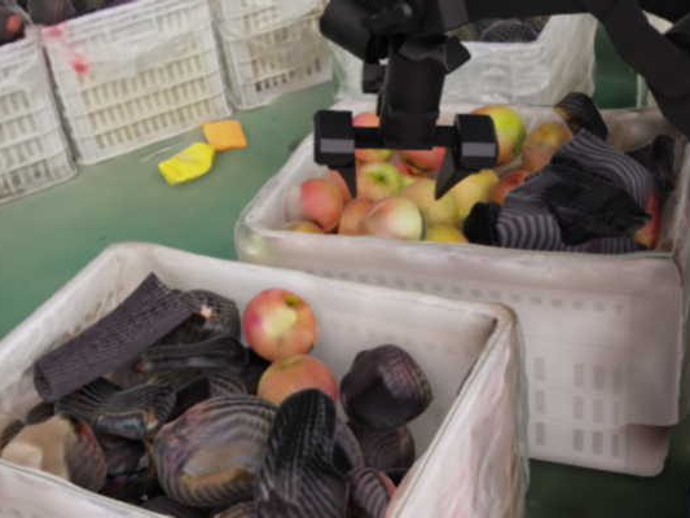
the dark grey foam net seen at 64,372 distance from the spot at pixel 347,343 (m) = 0.290
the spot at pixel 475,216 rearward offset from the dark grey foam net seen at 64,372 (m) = 0.157
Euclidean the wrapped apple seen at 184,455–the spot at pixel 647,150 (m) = 0.680
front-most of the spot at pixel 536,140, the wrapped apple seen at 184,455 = wrapped apple seen at 184,455
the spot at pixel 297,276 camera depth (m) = 1.068
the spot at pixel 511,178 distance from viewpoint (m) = 1.172
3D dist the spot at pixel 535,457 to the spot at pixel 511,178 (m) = 0.328
